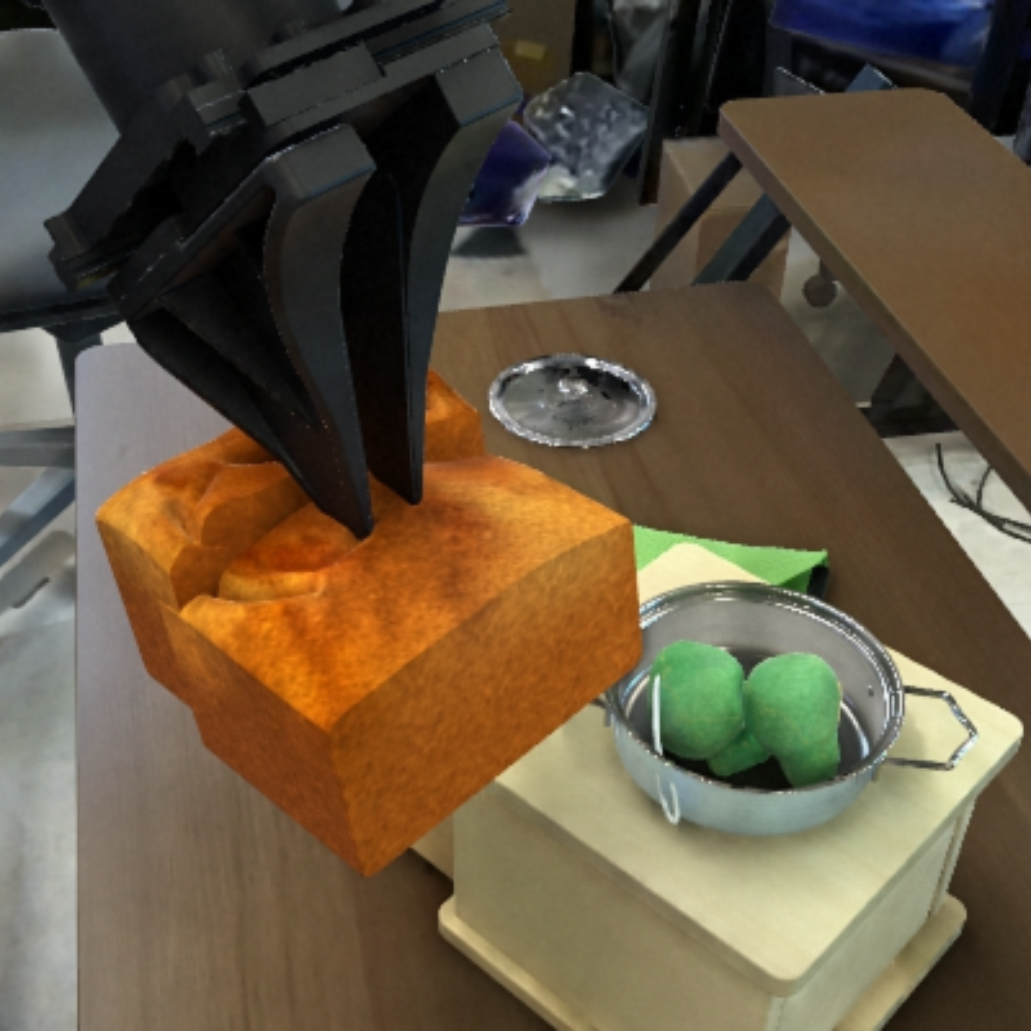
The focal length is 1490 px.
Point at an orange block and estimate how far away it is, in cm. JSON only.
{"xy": [344, 738], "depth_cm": 34.3}
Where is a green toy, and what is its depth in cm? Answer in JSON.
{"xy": [728, 728], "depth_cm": 48.3}
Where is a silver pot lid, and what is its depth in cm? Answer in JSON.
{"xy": [555, 403], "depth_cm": 86.5}
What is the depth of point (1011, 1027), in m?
0.548
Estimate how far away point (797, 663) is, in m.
0.492
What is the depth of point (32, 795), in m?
1.565
